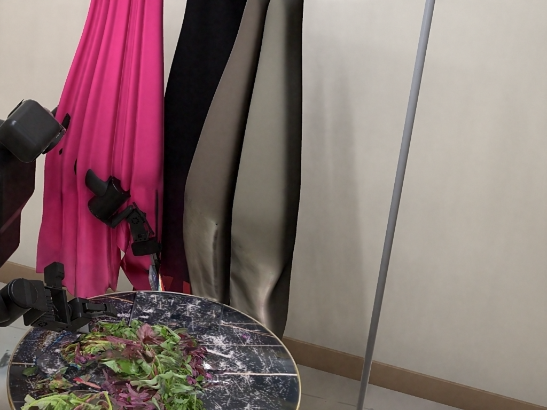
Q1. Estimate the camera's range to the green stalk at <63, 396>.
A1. 11.7 feet

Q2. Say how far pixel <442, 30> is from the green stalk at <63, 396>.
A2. 5.3 feet

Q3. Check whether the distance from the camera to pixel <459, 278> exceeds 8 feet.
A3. yes

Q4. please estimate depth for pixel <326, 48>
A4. 14.6 feet

